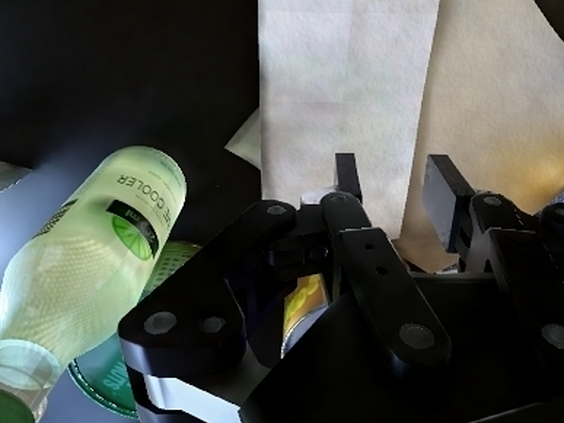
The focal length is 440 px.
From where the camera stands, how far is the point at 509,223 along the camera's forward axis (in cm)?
11.2

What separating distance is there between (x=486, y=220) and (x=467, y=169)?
144 millimetres

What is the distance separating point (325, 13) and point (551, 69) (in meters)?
0.123

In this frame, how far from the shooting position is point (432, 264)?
0.280 m

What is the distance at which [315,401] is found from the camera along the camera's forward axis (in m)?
0.073

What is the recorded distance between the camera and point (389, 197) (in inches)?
9.79

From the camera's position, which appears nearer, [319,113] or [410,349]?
[410,349]

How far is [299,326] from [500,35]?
7.09 inches

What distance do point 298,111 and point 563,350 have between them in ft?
0.563

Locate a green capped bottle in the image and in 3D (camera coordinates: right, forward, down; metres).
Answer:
[45,298], at (-0.078, 0.152, 0.028)

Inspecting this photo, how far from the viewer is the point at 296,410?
71mm

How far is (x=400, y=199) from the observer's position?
24.9 cm

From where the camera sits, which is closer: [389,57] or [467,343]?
[467,343]

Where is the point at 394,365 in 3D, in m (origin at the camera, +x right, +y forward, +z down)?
(0.019, 0.073, 0.026)

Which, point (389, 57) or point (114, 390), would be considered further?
point (114, 390)

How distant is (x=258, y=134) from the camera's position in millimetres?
238

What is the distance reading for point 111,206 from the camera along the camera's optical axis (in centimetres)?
18.9

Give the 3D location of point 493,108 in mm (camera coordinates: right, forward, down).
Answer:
(114, 225, -56)
